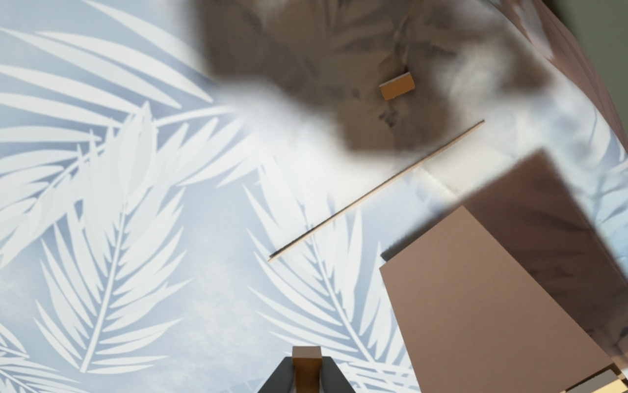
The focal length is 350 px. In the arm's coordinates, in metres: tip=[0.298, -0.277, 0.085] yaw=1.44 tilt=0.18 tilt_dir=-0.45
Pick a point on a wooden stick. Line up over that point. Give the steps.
Wooden stick: pixel (359, 201)
Where the gripper would land: (323, 168)
Gap right in the image ≈ 0.028 m
Gap up in the image ≈ -0.027 m
Image right, in the arm's axes = (cos(yaw), sin(yaw)) = (cos(1.44), sin(1.44)) = (0.130, 0.991)
Image up, in the arm's axes = (-sin(yaw), cos(yaw)) = (-0.991, 0.130)
Move = gap right * image right + gap up * image up = 0.028 * (0.130, 0.991) + (-0.027) * (-0.991, 0.130) = (0.030, 0.024) m
Goal = tip + move = (0.298, -0.277) + (0.030, 0.024) = (0.328, -0.253) m
Length of the move = sqrt(0.030^2 + 0.024^2) = 0.038 m
Lined up before the move (within 0.02 m)? 0.038 >= 0.02, so no
